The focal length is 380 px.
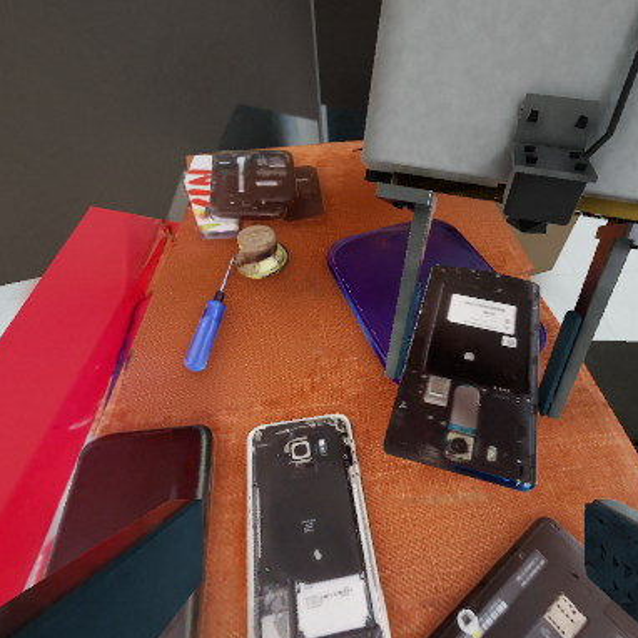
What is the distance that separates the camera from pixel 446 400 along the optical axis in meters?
0.20

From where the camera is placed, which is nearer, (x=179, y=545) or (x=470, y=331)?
(x=179, y=545)

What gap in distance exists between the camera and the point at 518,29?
150 mm

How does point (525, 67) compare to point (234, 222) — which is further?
point (234, 222)

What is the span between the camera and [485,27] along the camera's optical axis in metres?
0.15

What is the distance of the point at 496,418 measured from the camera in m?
0.19

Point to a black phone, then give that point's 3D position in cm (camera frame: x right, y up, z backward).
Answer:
(480, 383), at (9.2, -3.7, -20.3)

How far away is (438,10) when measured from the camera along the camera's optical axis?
0.521 feet

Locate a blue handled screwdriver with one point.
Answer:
[204,326]

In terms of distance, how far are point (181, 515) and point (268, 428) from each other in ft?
0.58

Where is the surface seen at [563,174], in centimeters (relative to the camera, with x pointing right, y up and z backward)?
(8.2, 4.8, -12.4)

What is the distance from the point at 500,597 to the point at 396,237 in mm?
321

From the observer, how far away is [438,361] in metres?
0.22

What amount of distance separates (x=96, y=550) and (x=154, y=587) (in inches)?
0.52

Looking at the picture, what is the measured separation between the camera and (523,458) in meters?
0.17

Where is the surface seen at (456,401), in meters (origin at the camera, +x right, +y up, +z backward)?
(0.077, -0.046, -0.197)

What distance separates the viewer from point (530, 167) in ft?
0.42

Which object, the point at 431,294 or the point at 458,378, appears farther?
the point at 431,294

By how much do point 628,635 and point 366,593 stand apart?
13.2 centimetres
